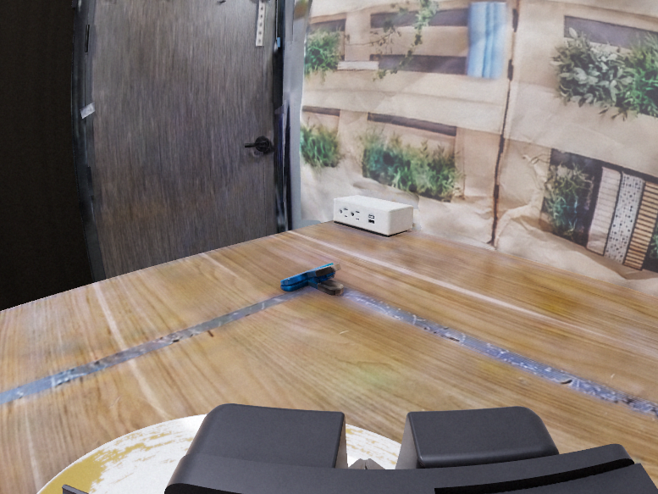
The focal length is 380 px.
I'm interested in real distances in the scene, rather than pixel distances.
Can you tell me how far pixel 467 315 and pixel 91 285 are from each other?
48.4 centimetres

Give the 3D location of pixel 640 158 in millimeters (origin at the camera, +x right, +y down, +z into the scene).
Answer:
(387, -116, 348)

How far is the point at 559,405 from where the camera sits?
228 millimetres

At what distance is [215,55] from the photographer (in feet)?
5.57

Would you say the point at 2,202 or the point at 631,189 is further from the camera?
the point at 2,202

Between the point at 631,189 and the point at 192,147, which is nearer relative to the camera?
the point at 631,189

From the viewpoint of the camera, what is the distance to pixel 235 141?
1.92 m

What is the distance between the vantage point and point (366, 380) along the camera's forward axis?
0.921 ft

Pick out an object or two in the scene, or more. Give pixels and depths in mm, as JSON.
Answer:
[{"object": "white box", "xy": [362, 211], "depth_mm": 664}]

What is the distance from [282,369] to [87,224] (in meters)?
1.58

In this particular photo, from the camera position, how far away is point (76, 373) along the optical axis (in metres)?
0.27

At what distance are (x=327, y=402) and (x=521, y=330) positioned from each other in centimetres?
21.0

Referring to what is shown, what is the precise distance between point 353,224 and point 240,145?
1.45 metres

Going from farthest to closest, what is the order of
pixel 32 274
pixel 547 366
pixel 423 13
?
1. pixel 32 274
2. pixel 423 13
3. pixel 547 366

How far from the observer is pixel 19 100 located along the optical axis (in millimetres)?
1084

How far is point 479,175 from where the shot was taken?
0.53 metres

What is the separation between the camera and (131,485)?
0.557 ft

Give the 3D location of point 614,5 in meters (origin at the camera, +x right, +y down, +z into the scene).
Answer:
(0.357, -0.317, 0.312)
